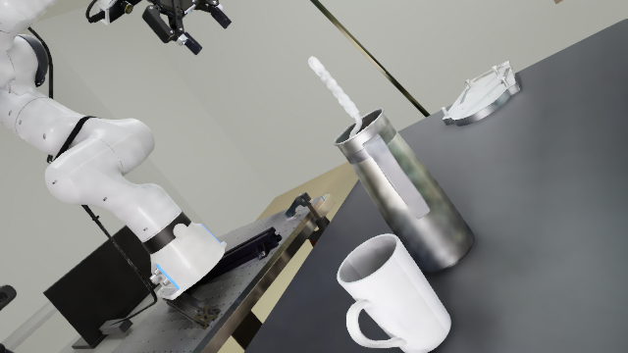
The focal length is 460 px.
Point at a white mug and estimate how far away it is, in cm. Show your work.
Location: (372, 285)
Edges: (347, 329), (425, 278)
Apparent size = √((425 − 347)² + (329 − 278)²) = 93 px
Real size ≈ 10.8 cm
Depth = focal length × real size ÷ apparent size = 460 × 10.8 ÷ 93 = 53.4 cm
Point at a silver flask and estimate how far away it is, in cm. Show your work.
Location: (423, 234)
Edges: (379, 211), (431, 174)
Apparent size = √((431 − 379)² + (211 − 174)²) = 64 px
Real size ≈ 8.9 cm
Depth = focal length × real size ÷ apparent size = 460 × 8.9 ÷ 64 = 64.0 cm
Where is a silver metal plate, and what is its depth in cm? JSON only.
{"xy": [481, 106], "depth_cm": 105.2}
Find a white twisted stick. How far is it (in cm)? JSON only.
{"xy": [340, 93], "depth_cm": 64.9}
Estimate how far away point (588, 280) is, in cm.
47.2
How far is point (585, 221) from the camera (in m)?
0.549
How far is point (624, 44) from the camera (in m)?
0.892
